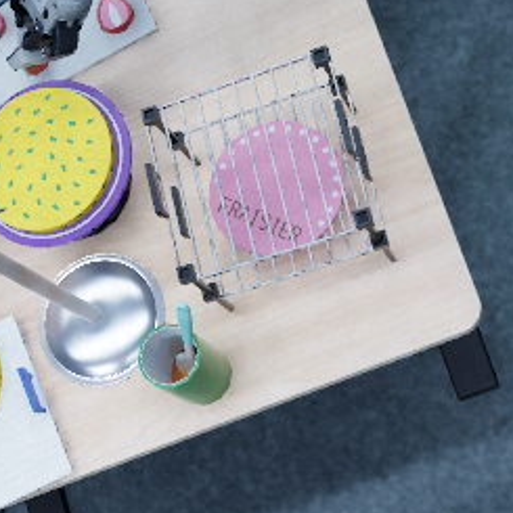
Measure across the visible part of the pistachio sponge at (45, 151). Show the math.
Real span: about 15.8 cm
Edges: (45, 87), (45, 232)
Span in pixels = 232 - 87 = 145 px
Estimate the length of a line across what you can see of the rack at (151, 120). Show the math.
Real span: about 19.8 cm
Edges: (153, 205), (353, 143)
Span in pixels = sqrt((353 - 153)^2 + (205 - 143)^2) = 209 px
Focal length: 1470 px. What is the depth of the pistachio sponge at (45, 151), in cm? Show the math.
Depth = focal length * real span / span in pixels = 1470 * 15.8 / 145 = 160.2 cm
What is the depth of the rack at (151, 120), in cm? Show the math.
Depth = focal length * real span / span in pixels = 1470 * 19.8 / 209 = 139.3 cm
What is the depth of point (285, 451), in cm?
213.1
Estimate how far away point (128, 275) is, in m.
1.590
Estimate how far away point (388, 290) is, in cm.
150.1
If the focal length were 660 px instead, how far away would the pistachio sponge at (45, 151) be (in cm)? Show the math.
Depth = focal length * real span / span in pixels = 660 * 15.8 / 145 = 71.9 cm
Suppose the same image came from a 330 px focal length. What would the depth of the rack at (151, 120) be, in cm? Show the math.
Depth = focal length * real span / span in pixels = 330 * 19.8 / 209 = 31.3 cm
